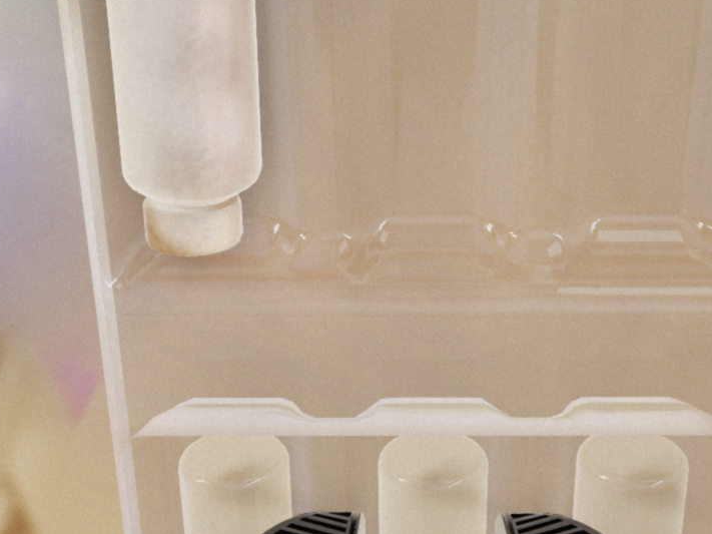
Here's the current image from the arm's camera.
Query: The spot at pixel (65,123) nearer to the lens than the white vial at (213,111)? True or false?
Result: False.
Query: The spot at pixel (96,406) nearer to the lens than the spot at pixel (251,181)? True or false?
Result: False.
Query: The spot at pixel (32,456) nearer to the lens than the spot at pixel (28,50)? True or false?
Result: False.
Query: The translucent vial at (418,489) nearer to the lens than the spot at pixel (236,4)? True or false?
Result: False.
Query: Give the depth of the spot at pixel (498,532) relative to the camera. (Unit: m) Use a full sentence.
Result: The z-distance from the camera to the spot at pixel (498,532) is 0.179 meters.
